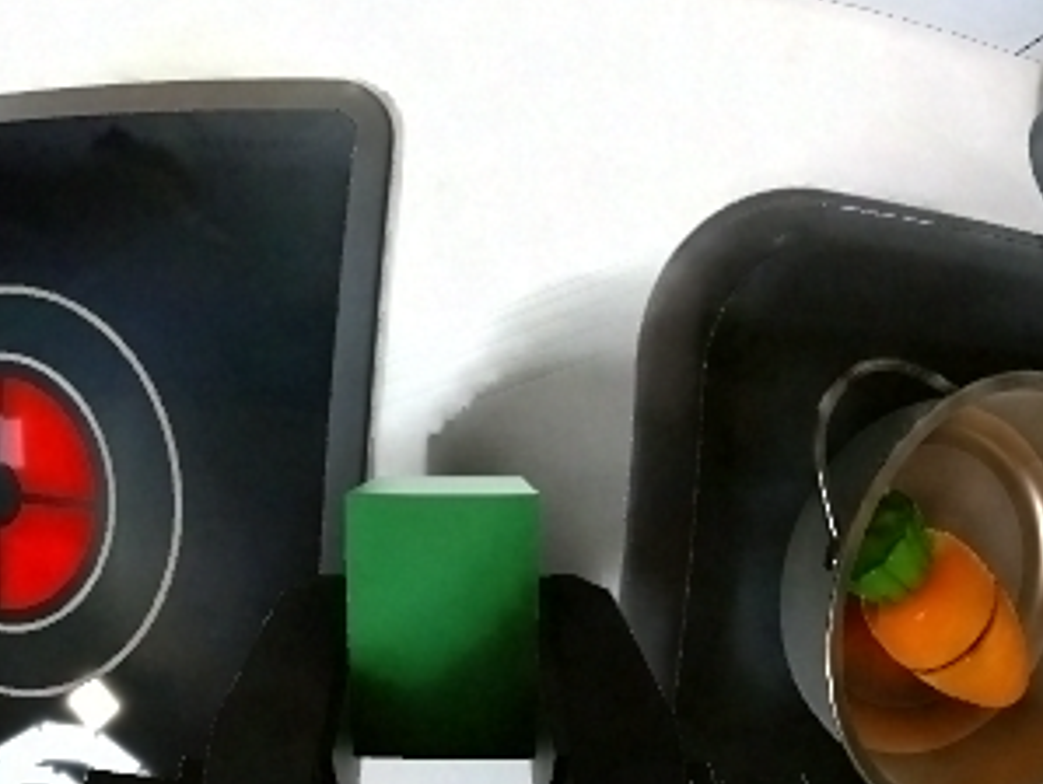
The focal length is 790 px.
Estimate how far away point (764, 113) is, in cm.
15.4
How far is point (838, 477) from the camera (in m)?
0.19
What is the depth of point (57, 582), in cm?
14.9
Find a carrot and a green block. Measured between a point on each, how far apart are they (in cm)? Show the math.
Carrot: pixel (995, 677), depth ≈ 18.0 cm
Green block: pixel (463, 589), depth ≈ 10.3 cm
Gap across the image ≈ 15.7 cm
Depth gap = 18.0 - 10.3 = 7.7 cm
Distance = √(gap across the image² + depth gap²) = √(15.7² + 7.7²) = 17.5 cm
